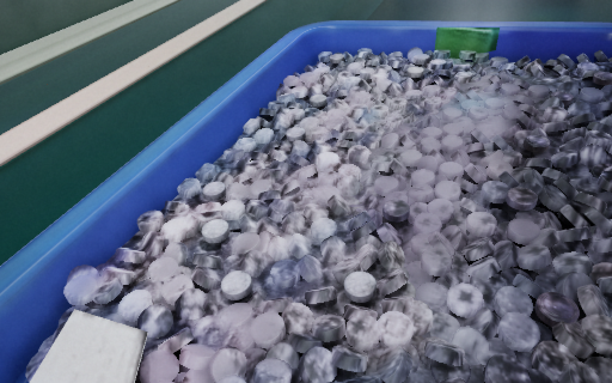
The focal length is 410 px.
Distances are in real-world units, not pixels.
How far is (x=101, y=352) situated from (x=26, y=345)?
41mm

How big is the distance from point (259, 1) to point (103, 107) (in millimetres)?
299

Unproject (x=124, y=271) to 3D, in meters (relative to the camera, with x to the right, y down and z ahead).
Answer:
(-0.071, 0.031, 0.161)

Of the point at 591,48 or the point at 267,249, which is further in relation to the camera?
the point at 591,48

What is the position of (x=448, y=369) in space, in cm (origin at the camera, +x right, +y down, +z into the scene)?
(4.3, 5.3, 12.2)

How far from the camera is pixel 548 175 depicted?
7.15 inches

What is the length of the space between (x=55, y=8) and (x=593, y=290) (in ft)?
2.62

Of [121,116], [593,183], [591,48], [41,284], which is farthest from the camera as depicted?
[121,116]

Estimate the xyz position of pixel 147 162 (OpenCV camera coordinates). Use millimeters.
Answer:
(-74, -14, 192)

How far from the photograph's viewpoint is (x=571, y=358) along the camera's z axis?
11.5cm

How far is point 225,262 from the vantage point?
0.16 metres

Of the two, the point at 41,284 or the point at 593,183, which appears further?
the point at 593,183

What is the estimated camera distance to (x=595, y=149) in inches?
7.53

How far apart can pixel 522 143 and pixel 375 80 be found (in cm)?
11.5

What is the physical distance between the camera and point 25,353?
14.3 cm

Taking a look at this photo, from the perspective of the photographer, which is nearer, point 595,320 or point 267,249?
point 595,320

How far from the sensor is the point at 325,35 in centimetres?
33.1

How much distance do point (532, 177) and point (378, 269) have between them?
3.26 inches

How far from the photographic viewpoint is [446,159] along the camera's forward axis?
214mm

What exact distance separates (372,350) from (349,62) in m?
0.24

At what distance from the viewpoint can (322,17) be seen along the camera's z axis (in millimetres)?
461

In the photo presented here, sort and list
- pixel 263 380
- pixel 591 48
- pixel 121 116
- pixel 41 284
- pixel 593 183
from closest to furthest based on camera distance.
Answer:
1. pixel 263 380
2. pixel 41 284
3. pixel 593 183
4. pixel 591 48
5. pixel 121 116

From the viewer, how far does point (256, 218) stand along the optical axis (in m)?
0.19
